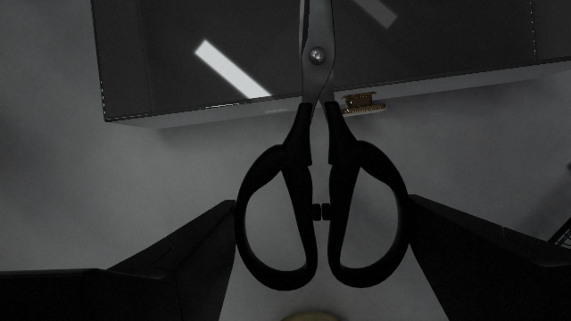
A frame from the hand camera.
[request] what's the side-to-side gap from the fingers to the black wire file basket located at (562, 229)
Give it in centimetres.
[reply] Should be 19.0 cm right.
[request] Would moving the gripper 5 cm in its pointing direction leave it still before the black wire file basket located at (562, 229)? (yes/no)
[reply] Yes.
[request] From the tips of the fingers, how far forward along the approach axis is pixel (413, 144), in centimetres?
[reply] Something like 15.4 cm.
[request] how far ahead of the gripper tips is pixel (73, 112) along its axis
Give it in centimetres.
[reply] 16.8 cm along the approach axis.
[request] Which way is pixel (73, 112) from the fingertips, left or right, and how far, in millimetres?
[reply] Maybe 188 mm left.
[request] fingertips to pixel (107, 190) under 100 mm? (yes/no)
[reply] No.
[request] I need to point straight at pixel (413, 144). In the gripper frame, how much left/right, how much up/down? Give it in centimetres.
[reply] The gripper should go 10.1 cm right and 2.2 cm down.
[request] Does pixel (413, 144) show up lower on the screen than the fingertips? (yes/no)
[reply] No.
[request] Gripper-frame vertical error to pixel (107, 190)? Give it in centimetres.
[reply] You'd move 6.0 cm down.
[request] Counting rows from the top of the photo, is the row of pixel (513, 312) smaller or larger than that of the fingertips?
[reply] The row number is larger for pixel (513, 312).
